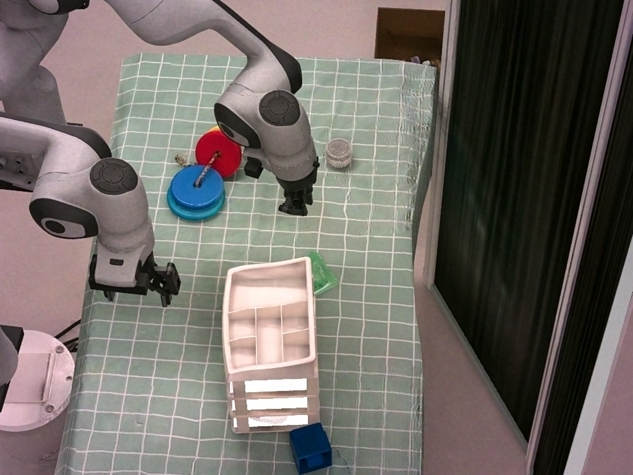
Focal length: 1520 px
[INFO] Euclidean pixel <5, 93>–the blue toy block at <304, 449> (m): 0.84
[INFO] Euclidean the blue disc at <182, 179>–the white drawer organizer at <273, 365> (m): 0.62
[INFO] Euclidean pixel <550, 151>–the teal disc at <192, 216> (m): 0.72
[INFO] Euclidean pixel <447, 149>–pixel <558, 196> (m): 0.54
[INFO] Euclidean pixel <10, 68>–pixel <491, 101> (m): 0.93
